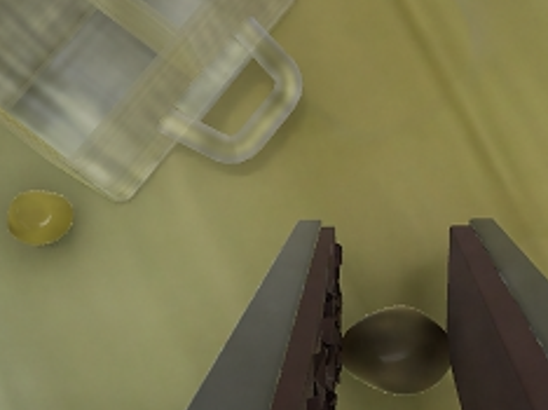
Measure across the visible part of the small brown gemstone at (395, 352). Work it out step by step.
Physical size ≈ 1.3 cm
Edges: (395, 306), (395, 395)
Size in pixels = 395 - 306 = 89 px
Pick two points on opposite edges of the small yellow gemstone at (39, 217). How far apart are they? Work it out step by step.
Physical size ≈ 1.0 cm
Edges: (39, 192), (39, 243)
Size in pixels = 243 - 192 = 51 px
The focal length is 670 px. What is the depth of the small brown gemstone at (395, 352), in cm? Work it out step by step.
Depth = focal length * physical size / size in pixels = 670 * 1.3 / 89 = 9.8 cm
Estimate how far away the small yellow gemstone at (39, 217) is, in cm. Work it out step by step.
Depth = focal length * physical size / size in pixels = 670 * 1.0 / 51 = 13.1 cm
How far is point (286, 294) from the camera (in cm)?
6.7
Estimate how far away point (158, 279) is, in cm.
14.2
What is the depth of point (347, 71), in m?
0.15
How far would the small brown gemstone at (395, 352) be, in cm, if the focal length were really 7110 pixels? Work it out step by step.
Depth = focal length * physical size / size in pixels = 7110 * 1.3 / 89 = 103.9 cm
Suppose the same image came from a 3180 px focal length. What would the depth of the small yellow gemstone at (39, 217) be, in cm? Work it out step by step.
Depth = focal length * physical size / size in pixels = 3180 * 1.0 / 51 = 62.4 cm
